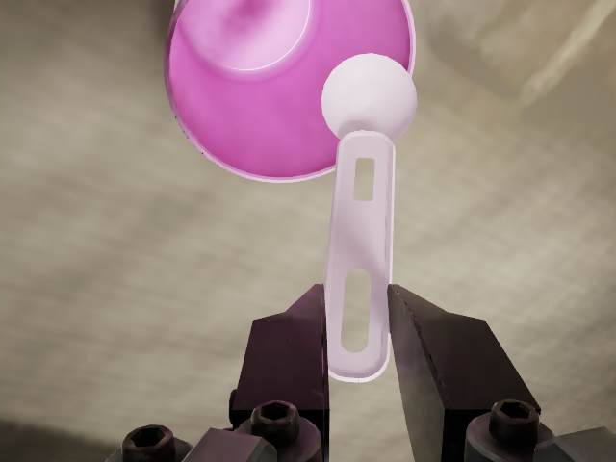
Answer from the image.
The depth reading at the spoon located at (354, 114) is 16.7 centimeters.
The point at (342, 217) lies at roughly 14.6 centimeters from the camera.
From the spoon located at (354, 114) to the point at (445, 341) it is 9.1 centimeters.
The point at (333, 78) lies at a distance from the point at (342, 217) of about 4.2 centimeters.
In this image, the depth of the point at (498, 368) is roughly 8.3 centimeters.
